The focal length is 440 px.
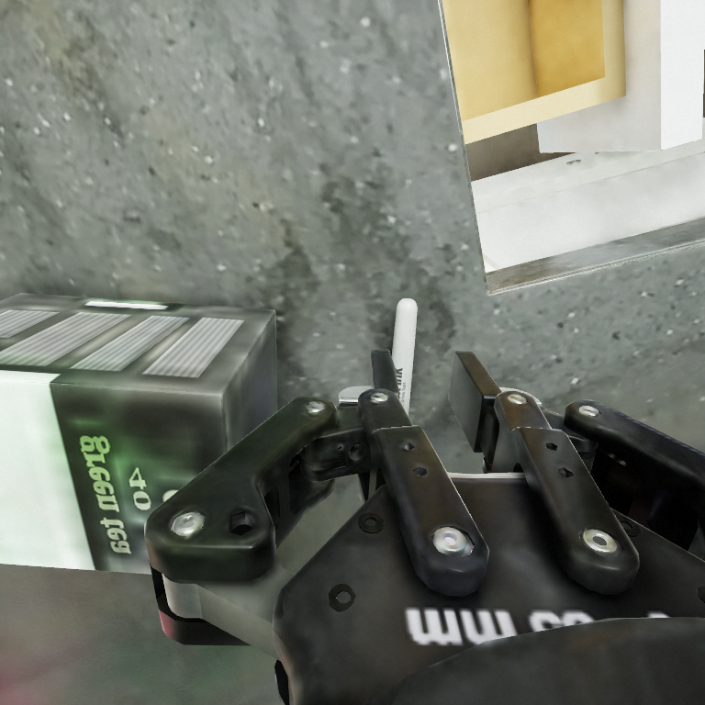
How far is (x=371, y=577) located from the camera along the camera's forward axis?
0.074m

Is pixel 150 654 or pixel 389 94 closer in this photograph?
pixel 389 94

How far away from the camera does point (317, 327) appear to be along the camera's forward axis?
22.4cm

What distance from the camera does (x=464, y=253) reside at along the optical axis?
206 mm

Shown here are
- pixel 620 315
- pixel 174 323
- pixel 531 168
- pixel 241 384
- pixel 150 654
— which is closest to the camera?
pixel 241 384

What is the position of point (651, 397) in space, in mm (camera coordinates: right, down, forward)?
(158, 24, 233)

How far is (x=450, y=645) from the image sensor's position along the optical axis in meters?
0.063

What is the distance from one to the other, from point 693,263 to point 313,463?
201mm

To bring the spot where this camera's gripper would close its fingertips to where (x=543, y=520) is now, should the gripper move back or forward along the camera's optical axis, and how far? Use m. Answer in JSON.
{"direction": "back", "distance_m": 0.089}

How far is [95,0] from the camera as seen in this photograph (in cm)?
17.2

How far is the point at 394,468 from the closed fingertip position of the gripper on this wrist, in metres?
0.086

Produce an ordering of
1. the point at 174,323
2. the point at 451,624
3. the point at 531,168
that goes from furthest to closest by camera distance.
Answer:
the point at 531,168
the point at 174,323
the point at 451,624

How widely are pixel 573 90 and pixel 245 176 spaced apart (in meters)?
0.185

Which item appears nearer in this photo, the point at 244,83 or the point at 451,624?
the point at 451,624

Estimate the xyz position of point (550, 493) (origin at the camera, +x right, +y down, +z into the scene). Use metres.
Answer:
(0.038, 0.027, 0.084)

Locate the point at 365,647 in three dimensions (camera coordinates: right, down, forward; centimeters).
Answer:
(0.2, 4.2, 6.2)

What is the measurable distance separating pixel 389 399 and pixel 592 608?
0.067m

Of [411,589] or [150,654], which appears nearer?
[411,589]

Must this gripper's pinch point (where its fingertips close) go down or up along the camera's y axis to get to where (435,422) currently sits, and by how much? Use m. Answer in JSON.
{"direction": "down", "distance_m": 0.032}

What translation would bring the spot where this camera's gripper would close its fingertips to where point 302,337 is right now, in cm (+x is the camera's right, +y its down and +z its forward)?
(-5.2, -1.5, 5.3)

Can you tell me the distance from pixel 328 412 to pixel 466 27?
0.330m

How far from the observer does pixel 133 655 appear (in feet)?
1.118

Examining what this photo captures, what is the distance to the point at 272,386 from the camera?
0.732ft

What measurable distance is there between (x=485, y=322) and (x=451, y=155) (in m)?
0.080

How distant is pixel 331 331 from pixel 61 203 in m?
0.139

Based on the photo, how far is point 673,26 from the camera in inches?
7.93

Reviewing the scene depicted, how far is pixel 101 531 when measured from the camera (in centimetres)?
16.7
